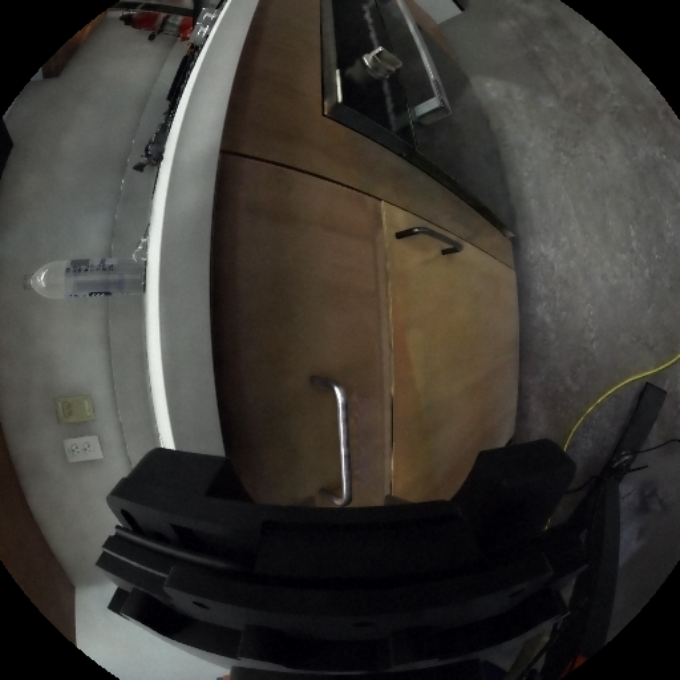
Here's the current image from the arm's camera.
side shift to align with the oven knob located at (377, 68): Right 0.039 meters.
required TCP move to reach the point at (344, 278): Left 0.002 meters; up 0.109 meters; forward 0.135 meters.
three-part gripper move to the point at (379, 168): Right 0.037 meters; up 0.232 meters; forward 0.209 meters.
nearest fingertip candidate the cupboard door located at (442, 433) vs the point at (395, 434): The point at (395, 434).
the oven knob located at (377, 68) offset from fingertips along pointing direction: 0.200 meters.
